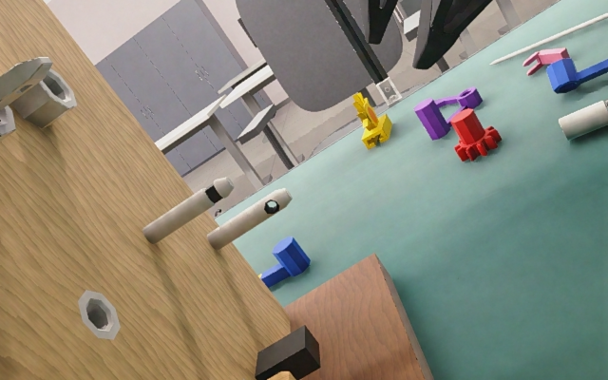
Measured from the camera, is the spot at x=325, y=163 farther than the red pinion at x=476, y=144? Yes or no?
yes
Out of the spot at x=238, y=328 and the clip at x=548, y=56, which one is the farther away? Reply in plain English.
Farther: the clip at x=548, y=56
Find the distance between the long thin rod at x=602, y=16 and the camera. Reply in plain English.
Close to 45.5 centimeters.
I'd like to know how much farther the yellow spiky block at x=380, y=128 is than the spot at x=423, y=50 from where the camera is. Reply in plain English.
About 22.3 centimeters.
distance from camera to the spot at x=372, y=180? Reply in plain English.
47.1 centimeters from the camera.
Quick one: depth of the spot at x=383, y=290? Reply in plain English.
It's roughly 26.7 centimeters from the lens.
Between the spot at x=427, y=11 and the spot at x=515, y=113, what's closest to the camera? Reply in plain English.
I'd say the spot at x=427, y=11.
